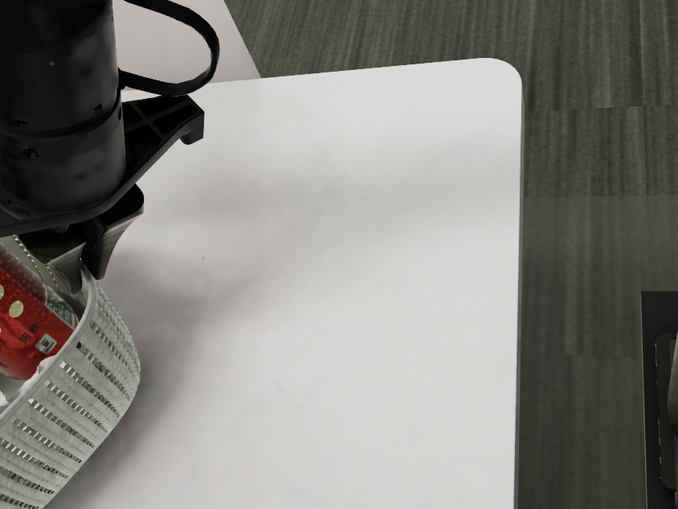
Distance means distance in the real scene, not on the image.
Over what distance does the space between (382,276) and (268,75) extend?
132.3cm

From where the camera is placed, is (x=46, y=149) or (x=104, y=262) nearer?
(x=46, y=149)

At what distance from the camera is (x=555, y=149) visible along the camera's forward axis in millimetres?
1454

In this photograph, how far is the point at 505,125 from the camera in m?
0.555

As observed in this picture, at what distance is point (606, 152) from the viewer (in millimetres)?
1422

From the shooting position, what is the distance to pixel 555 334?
49.76 inches

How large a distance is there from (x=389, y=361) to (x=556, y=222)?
3.151 ft

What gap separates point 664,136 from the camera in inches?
55.38

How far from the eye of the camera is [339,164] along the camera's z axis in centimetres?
57.6

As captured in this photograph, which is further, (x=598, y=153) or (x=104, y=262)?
(x=598, y=153)

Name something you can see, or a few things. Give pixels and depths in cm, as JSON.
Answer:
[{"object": "green basket", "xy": [104, 330], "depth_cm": 42.0}]

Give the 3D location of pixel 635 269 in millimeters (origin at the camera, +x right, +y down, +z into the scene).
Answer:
(476, 25, 1286)

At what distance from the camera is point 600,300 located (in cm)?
127.4

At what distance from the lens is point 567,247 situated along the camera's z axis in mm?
1341

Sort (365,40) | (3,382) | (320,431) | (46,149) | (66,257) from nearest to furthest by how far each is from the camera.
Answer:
(46,149)
(66,257)
(320,431)
(3,382)
(365,40)

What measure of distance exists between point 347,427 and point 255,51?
1.475 meters

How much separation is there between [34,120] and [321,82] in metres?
0.347

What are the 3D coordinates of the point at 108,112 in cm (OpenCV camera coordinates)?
(-9.3, -5.7, 32.9)
